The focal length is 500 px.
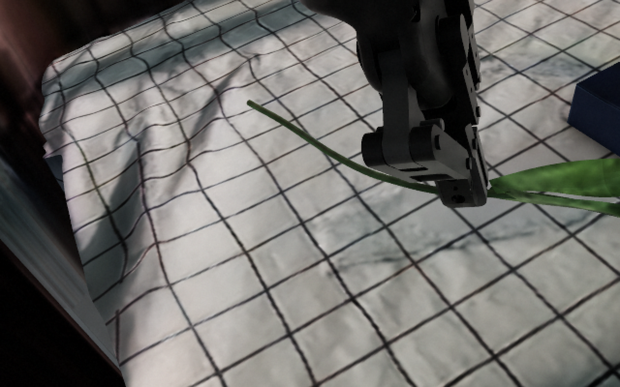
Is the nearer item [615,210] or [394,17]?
[394,17]

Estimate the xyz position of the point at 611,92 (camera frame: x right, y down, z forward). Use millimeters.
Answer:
(214, -72, 356)

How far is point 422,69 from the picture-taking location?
0.537 feet

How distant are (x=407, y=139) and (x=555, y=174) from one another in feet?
0.370

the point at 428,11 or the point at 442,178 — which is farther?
the point at 442,178

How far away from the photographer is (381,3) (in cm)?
15.3

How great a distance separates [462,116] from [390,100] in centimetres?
4.8

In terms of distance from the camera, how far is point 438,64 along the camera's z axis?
0.582 feet

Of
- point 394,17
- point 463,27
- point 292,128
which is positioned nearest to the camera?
point 394,17

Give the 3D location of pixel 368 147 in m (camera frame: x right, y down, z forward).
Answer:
(0.020, -0.015, 0.169)

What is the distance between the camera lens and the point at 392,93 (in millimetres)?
168

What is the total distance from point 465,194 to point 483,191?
1.2 cm

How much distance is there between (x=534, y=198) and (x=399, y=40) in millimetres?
125

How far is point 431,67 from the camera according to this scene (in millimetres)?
169

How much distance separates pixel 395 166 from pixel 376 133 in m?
0.014

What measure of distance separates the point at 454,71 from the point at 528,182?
0.088 metres

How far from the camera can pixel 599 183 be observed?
0.231 m

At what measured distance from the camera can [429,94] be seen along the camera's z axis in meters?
0.179

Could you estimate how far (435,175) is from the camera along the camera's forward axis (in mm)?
207

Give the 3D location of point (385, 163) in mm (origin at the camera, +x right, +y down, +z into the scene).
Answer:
(25, -10, 170)

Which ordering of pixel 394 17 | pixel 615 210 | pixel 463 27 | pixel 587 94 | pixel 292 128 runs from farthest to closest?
pixel 587 94
pixel 292 128
pixel 615 210
pixel 463 27
pixel 394 17

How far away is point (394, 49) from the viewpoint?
166 millimetres

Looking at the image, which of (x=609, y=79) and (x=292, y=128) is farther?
(x=609, y=79)
